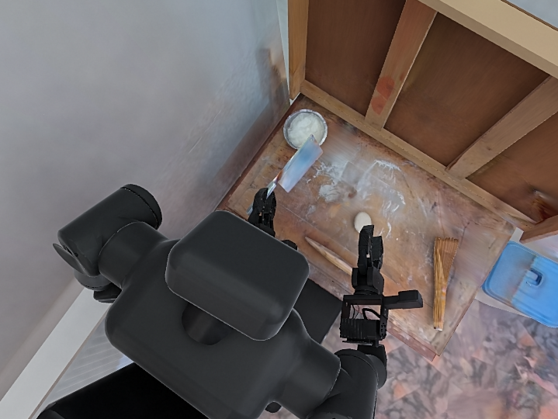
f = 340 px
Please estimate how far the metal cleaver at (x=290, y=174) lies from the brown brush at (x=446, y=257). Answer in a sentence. The vector from the metal cleaver at (x=290, y=174) to the brown brush at (x=446, y=257) has a length of 566 mm.
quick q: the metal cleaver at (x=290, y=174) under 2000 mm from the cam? yep
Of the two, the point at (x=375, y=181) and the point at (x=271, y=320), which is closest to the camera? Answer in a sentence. Measured from the camera, the closer of the point at (x=375, y=181) and the point at (x=271, y=320) is the point at (x=271, y=320).
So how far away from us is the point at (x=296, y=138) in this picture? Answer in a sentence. The point at (x=296, y=138) sits 1201 mm from the camera.
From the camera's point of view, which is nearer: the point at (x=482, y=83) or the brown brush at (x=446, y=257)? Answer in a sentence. Depth-wise, of the point at (x=482, y=83) and the brown brush at (x=446, y=257), the nearer is the point at (x=482, y=83).
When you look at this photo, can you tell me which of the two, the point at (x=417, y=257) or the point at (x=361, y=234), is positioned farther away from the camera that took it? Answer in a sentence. Between the point at (x=417, y=257) and the point at (x=361, y=234), the object deeper in the scene is the point at (x=417, y=257).
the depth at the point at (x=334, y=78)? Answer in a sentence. From where the picture was taken, the point at (x=334, y=78) is about 1071 mm away.
